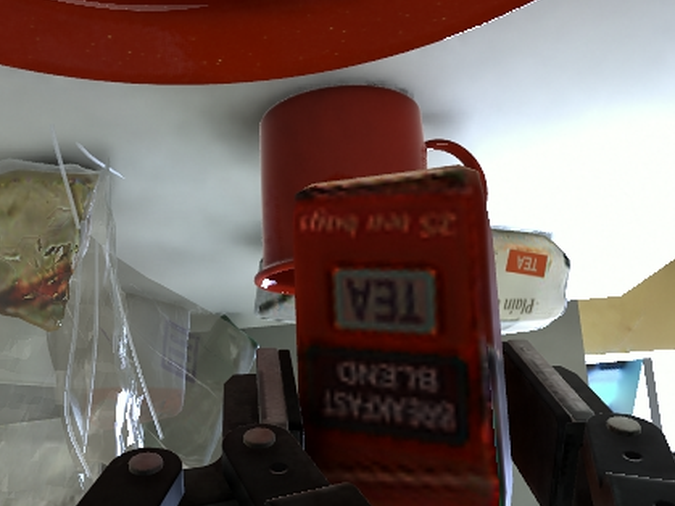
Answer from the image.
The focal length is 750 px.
So how far away from us is the spot at (482, 413) in this picture? Approximately 13.5 cm.
When you look at this photo, can you tell me which of the two, the spot at (508, 284) or the spot at (471, 501), is positioned farther away from the camera that took it? Probably the spot at (508, 284).
please estimate depth for the red box seen at (361, 331) It's about 14.1 cm away.
Which is further into the scene, the spot at (332, 158) or the spot at (585, 426)? The spot at (332, 158) is further away.
ok so the spot at (277, 107) and the spot at (600, 435), which one is further away from the camera in this shot the spot at (277, 107)
Judging from the image, how far is the spot at (508, 284) from the spot at (471, 501)? I get 49.7 cm.
